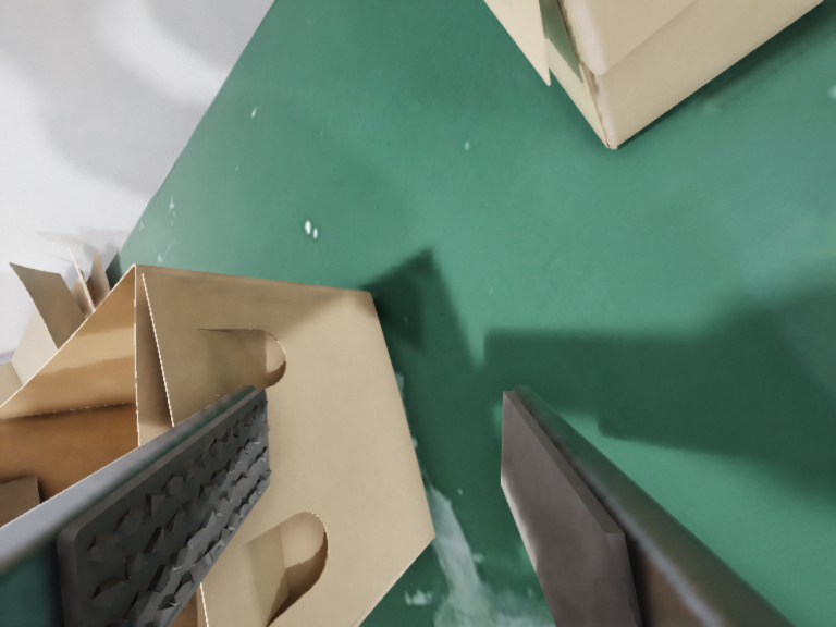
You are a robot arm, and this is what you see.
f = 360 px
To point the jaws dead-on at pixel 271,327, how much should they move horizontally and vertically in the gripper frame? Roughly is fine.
It's 4 cm left and 2 cm up in the gripper's frame.

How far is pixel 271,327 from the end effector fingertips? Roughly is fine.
My estimate: 6 cm.

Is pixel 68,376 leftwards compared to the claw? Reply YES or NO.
YES.

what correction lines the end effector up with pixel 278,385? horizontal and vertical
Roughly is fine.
Move 4 cm left and 1 cm up.

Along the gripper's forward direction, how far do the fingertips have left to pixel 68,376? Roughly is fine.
Something like 7 cm.

